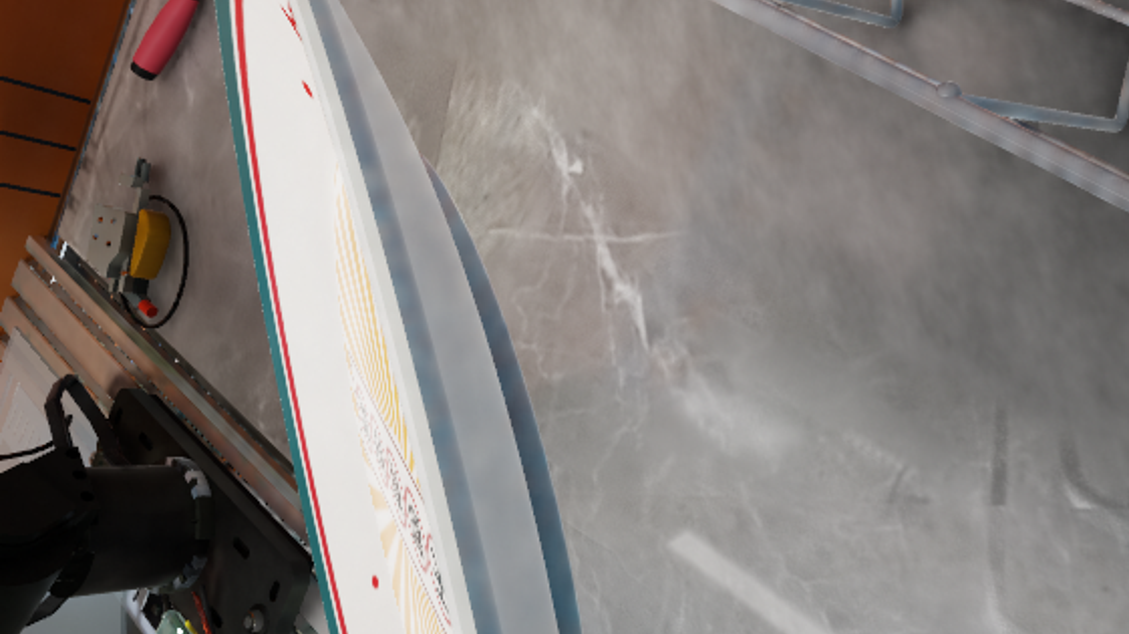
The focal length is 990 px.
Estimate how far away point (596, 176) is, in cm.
41.2
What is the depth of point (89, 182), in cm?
66.5
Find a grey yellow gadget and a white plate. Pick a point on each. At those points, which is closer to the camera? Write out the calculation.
Grey yellow gadget: pixel (131, 240), depth ≈ 59.2 cm
White plate: pixel (395, 310), depth ≈ 6.5 cm
Compare the depths: 6.5 < 59.2
Closer: white plate
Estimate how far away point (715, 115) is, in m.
0.382
